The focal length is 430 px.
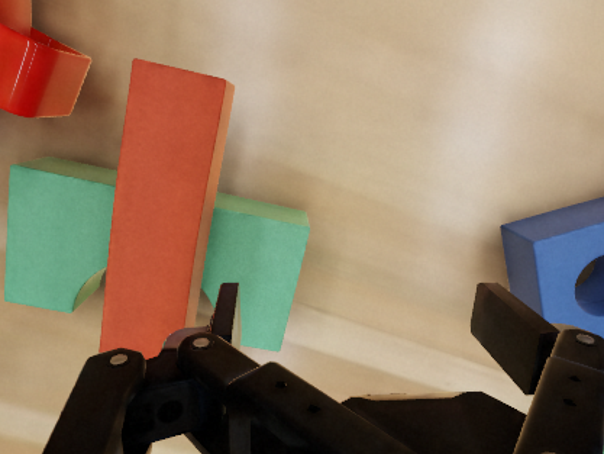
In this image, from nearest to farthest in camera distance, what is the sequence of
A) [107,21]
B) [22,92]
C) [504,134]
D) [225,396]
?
[225,396] < [22,92] < [107,21] < [504,134]

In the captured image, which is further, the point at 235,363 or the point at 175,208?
the point at 175,208

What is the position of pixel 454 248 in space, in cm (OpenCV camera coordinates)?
(9.5, 1.4, 26.9)

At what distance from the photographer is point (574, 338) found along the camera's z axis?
0.113m

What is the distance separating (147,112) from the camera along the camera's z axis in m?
0.168

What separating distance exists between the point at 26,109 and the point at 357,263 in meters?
0.188

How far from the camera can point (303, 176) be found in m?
0.252

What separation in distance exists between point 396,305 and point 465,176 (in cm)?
9.1

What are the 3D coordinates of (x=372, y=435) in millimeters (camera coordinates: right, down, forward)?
(12, 36, 73)

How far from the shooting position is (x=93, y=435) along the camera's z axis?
7.5 cm

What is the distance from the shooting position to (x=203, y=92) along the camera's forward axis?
6.61 inches

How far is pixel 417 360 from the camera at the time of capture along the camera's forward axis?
0.288m

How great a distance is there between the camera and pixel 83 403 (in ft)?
0.274

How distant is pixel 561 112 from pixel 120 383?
0.873 ft

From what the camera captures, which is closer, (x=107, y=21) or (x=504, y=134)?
(x=107, y=21)

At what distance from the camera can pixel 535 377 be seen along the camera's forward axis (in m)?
0.124

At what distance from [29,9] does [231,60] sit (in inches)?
3.99
